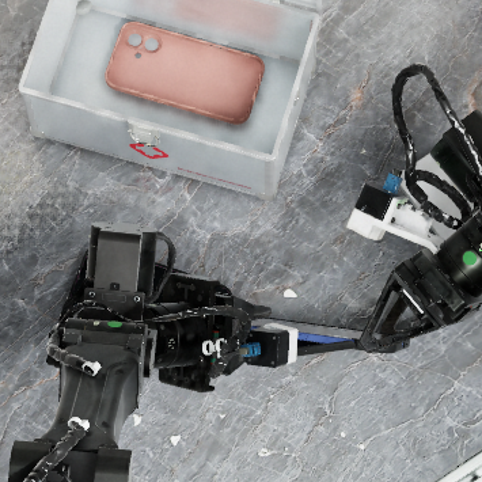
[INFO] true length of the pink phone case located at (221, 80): 0.15 m
